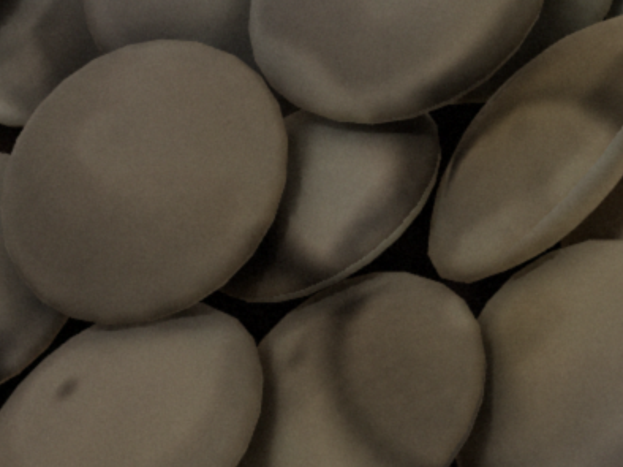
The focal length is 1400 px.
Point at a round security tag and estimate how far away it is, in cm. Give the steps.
Location: (165, 193)
Edge pixels: (33, 292), (254, 71)
Apparent span = √((254 - 33)² + (292 - 71)²) = 313 px
True span ≈ 4.4 cm
Distance from the camera = focal length × true span / apparent span = 1400 × 4.4 / 313 = 19.7 cm
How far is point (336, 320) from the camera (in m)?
0.189
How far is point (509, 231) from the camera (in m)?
0.178
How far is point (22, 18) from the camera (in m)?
0.231
